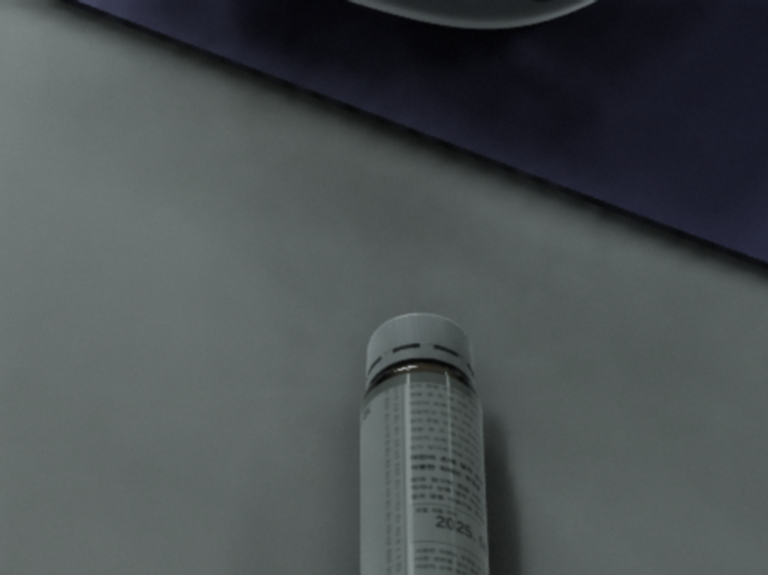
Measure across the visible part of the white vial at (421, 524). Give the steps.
Actual span ≈ 2.4 cm
Opposite edges: (360, 524), (486, 524)
Span in the image = 486 − 360 = 126 px
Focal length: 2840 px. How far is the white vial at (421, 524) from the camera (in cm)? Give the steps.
Depth = focal length × actual span ÷ span in the image = 2840 × 2.4 ÷ 126 = 54.1 cm
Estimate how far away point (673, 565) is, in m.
0.546
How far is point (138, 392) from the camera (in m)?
0.577
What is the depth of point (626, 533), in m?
0.551
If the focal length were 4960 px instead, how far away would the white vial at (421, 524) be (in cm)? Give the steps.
Depth = focal length × actual span ÷ span in the image = 4960 × 2.4 ÷ 126 = 94.5 cm
